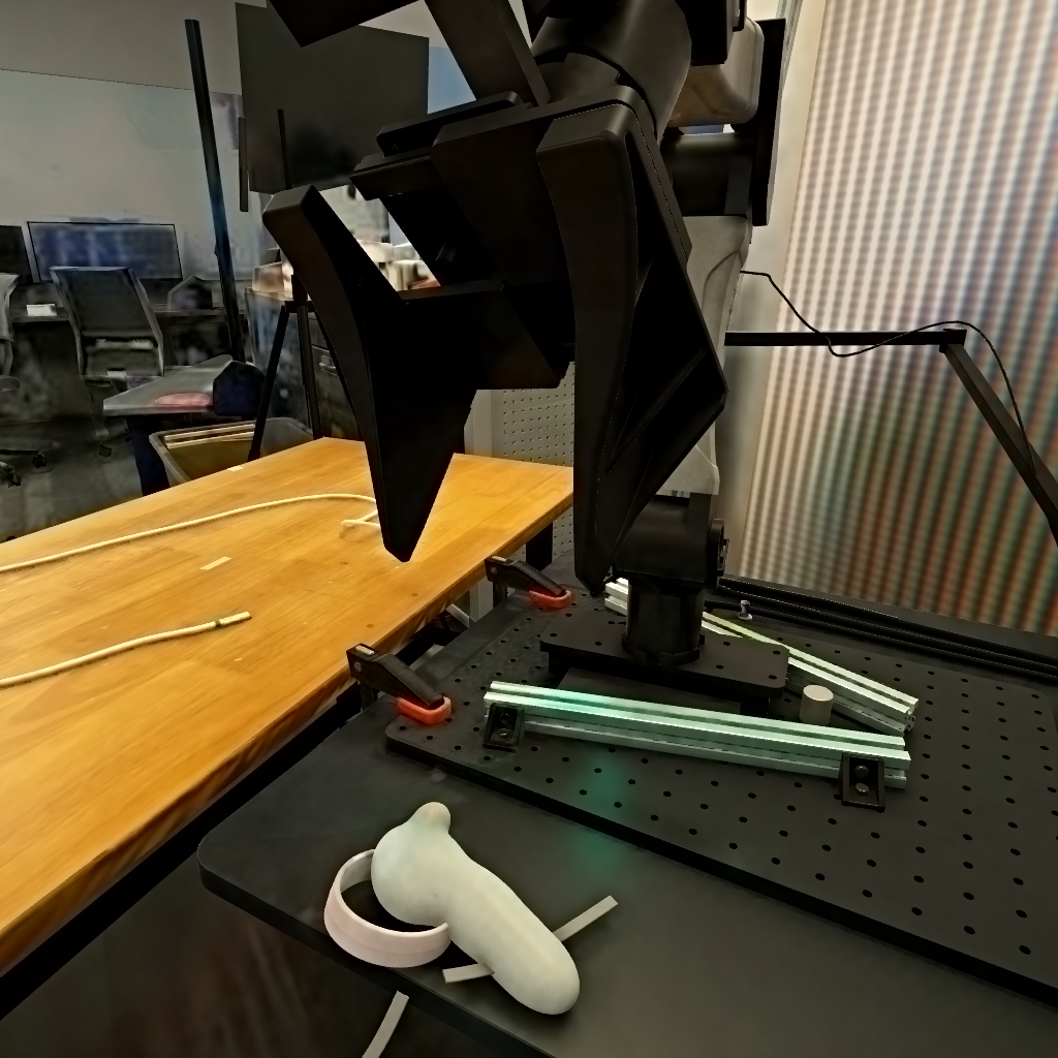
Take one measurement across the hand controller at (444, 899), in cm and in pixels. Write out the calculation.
Real size: about 13.5 cm
Edge pixels: (350, 859), (568, 953)
Size in pixels = sqrt((568 - 350)^2 + (953 - 859)^2) = 237 px
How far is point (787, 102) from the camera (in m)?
1.792
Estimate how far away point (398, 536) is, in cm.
25.8
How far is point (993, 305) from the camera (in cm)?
137.2
